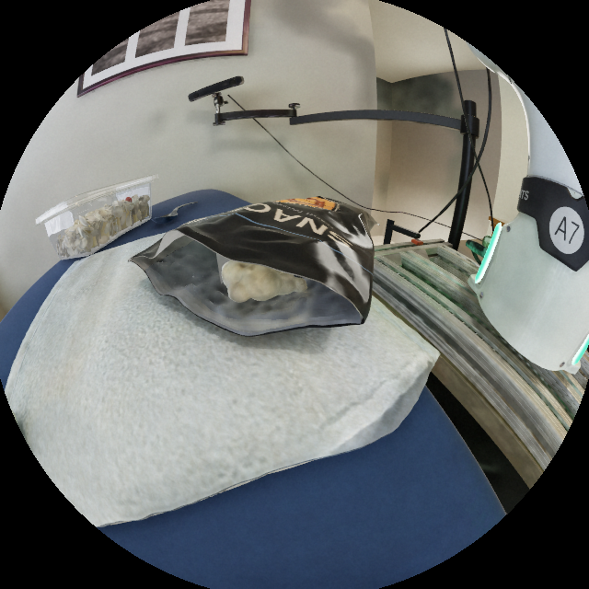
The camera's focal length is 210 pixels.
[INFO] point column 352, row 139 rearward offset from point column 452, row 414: 50.7 centimetres.
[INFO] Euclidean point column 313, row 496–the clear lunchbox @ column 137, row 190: 34.6 centimetres.
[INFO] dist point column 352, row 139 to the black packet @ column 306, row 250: 90.3 centimetres.
